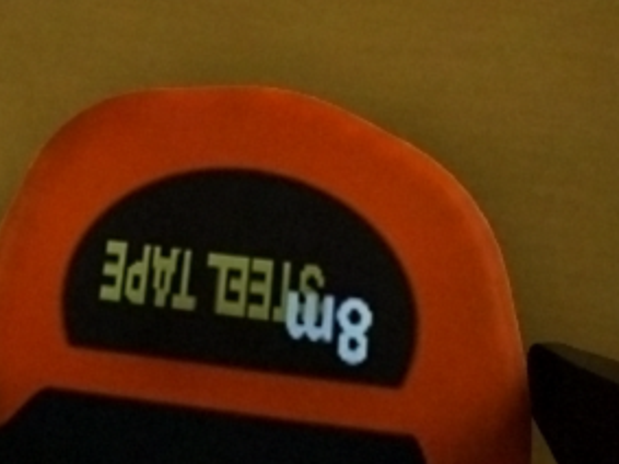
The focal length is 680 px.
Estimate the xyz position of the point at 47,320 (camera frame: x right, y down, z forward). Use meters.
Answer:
(-0.037, 0.013, 0.093)

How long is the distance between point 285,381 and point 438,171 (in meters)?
0.039

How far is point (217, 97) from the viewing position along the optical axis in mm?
104

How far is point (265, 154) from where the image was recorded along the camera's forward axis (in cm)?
10.3

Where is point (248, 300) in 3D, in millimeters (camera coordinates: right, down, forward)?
(-9, 10, 98)

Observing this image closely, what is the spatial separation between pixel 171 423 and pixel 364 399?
0.026 m

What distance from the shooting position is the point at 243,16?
15.6 centimetres

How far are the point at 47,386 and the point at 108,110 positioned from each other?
0.041 metres

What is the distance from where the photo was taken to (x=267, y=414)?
95mm

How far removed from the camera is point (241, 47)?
0.155 m

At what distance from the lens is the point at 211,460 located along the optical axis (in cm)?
9.3

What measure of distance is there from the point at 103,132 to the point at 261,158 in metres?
0.024

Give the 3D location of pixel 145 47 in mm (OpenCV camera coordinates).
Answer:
(-38, -43, 151)

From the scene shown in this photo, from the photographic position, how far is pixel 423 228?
0.341 feet

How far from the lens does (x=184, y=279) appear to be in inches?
3.83

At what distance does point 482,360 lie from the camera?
0.101 meters
